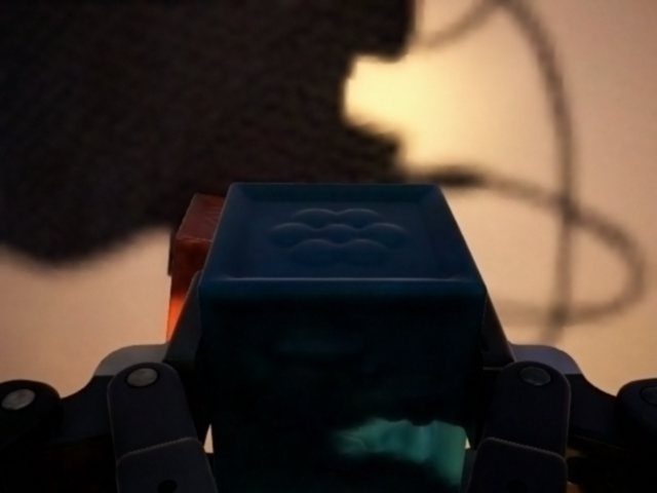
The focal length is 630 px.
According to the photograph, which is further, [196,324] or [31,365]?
[31,365]

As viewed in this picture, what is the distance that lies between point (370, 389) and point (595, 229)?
0.787ft

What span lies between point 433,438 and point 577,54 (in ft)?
0.722

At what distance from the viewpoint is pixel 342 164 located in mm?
308

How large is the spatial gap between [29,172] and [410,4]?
0.196 metres

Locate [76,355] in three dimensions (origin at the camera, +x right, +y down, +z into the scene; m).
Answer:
(-0.140, 0.061, 0.352)

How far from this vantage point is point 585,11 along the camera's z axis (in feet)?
0.920

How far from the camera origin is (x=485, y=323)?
4.96 inches

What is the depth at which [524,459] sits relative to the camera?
0.085m

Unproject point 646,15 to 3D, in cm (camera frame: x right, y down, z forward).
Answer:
(14.1, -10.2, 28.2)

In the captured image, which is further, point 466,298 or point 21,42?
point 21,42

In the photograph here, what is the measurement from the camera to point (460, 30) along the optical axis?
0.927 ft

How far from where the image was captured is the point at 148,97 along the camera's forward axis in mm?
292

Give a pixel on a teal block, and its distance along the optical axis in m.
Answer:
(361, 313), 0.121 m

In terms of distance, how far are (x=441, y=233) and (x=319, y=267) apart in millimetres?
30

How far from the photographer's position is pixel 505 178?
313 mm

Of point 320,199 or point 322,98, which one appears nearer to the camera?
point 320,199

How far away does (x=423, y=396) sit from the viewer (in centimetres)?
12.7
